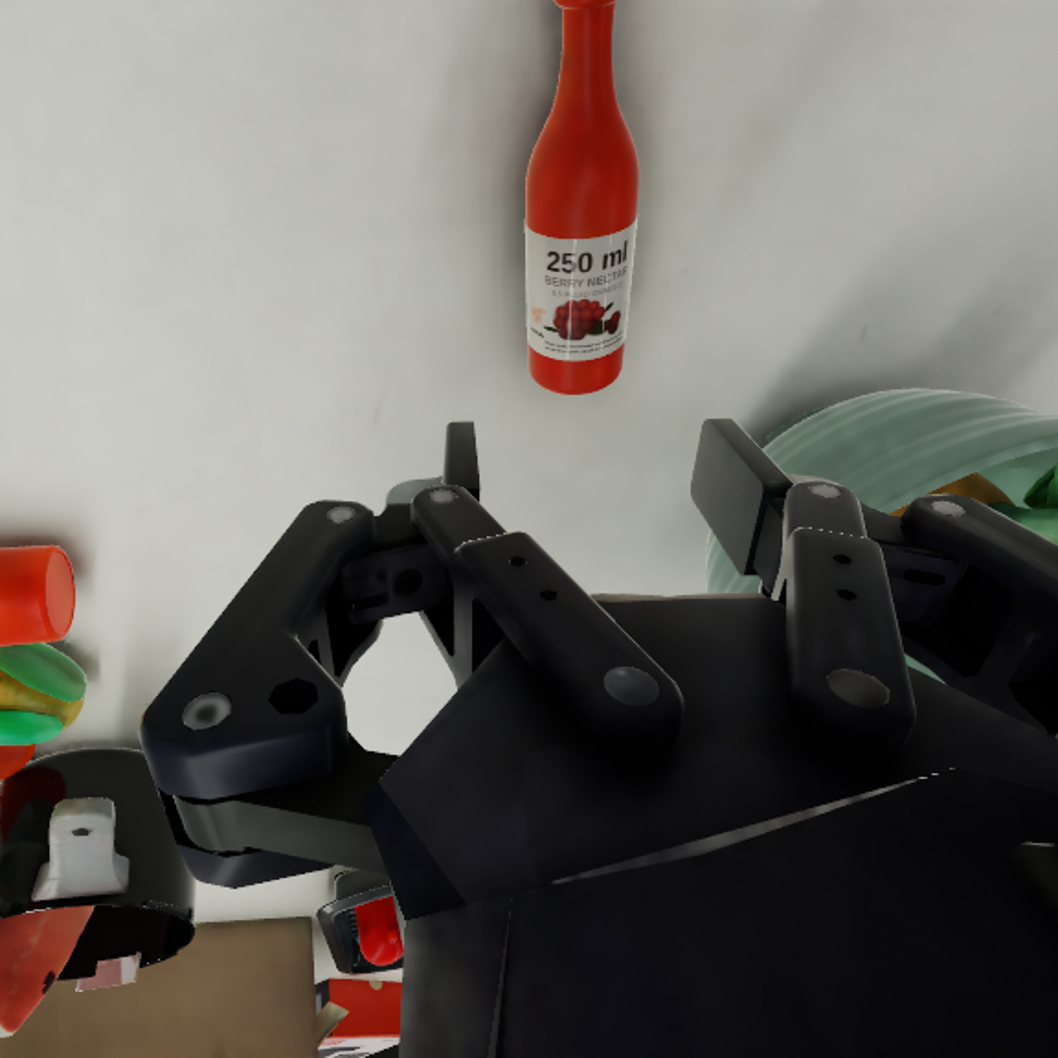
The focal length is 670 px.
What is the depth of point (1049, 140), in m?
0.221
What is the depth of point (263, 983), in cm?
56.4
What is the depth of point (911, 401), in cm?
23.5
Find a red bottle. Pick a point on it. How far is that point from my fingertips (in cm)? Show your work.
Where the fingertips would meet: at (582, 441), depth ≈ 16.8 cm
Red bottle: at (588, 338), depth ≈ 20.3 cm
Forward = object depth - fingertip depth = 20.3 - 16.8 = 3.5 cm
Right of the fingertips ≈ 1.0 cm
Down from the fingertips ≈ -3.6 cm
Total distance = √(forward² + right² + down²) = √(3.5² + 1.0² + (-3.6)²) = 5.1 cm
